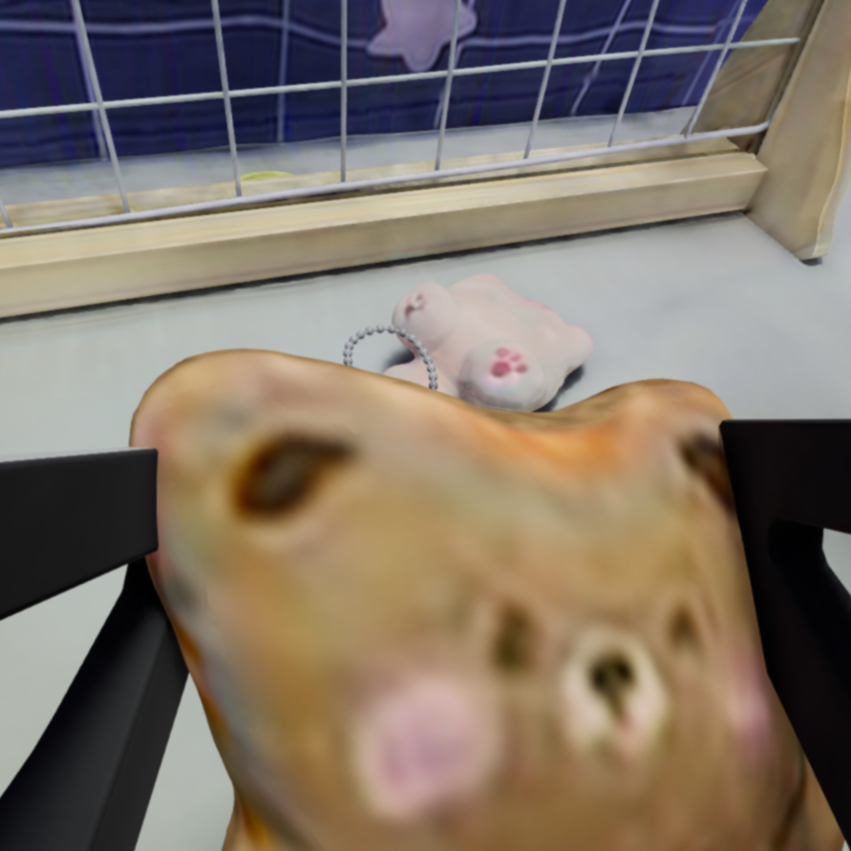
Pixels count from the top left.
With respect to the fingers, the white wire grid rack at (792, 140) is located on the right.
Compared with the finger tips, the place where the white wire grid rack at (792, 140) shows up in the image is higher.
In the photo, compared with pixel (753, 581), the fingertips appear higher.
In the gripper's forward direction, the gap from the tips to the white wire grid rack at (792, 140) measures 33.2 centimetres.
